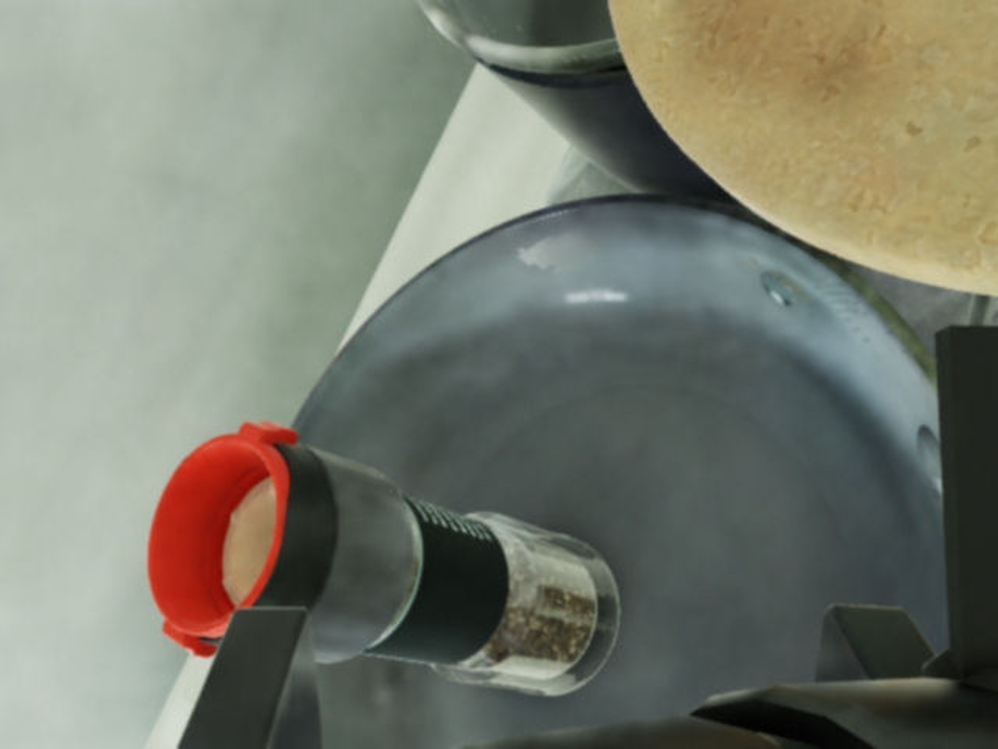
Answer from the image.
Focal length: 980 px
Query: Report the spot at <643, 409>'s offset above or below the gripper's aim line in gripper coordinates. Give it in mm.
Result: down by 44 millimetres
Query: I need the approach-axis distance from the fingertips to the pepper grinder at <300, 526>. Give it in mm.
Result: 70 millimetres
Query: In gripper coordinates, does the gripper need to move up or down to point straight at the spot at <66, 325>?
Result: down
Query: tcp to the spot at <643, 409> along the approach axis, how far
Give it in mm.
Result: 170 millimetres
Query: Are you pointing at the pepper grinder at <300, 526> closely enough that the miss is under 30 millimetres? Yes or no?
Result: no
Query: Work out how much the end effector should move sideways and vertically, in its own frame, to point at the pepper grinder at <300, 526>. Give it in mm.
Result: left by 41 millimetres, then down by 24 millimetres
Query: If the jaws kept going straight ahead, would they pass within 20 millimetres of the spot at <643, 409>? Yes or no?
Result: no
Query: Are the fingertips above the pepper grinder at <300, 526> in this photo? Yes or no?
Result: no
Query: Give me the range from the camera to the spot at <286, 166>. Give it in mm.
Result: 398 millimetres
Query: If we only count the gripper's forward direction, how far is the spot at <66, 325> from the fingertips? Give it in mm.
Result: 262 millimetres
